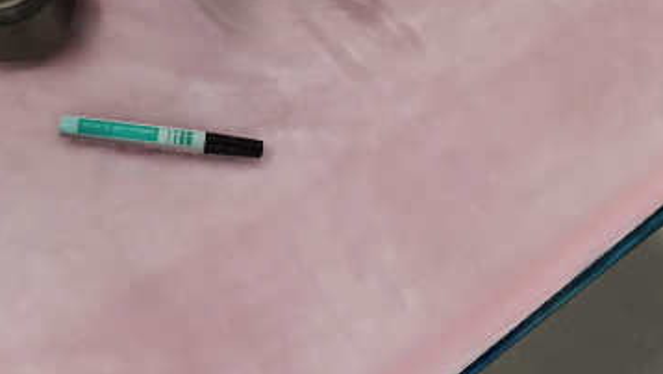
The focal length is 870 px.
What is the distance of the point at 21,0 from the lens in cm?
58.1

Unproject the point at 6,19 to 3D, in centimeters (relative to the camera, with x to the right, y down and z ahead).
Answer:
(-21.8, -11.2, 57.7)

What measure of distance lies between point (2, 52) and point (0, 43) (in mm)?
12

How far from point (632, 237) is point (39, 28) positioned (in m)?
0.477

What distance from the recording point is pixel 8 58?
2.000 feet

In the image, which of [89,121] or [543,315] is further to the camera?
[543,315]

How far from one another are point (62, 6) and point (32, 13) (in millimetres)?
29

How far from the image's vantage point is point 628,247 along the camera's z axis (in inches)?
27.26

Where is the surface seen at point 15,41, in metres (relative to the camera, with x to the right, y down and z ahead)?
(-0.218, -0.100, 0.595)

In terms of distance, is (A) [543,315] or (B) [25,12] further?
(A) [543,315]

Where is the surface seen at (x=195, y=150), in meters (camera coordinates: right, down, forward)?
(-0.098, -0.026, 0.626)

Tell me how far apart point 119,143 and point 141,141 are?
1.6 cm

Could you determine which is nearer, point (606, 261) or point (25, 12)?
point (25, 12)

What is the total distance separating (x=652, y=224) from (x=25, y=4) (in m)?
0.505

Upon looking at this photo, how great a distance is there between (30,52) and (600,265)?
45.8cm

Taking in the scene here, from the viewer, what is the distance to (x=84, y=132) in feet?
1.996

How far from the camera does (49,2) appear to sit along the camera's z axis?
0.588 metres

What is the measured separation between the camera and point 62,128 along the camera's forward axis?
0.606 metres

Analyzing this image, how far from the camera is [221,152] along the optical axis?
24.76 inches

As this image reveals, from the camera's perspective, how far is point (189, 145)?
622mm

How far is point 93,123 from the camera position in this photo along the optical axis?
0.610 m
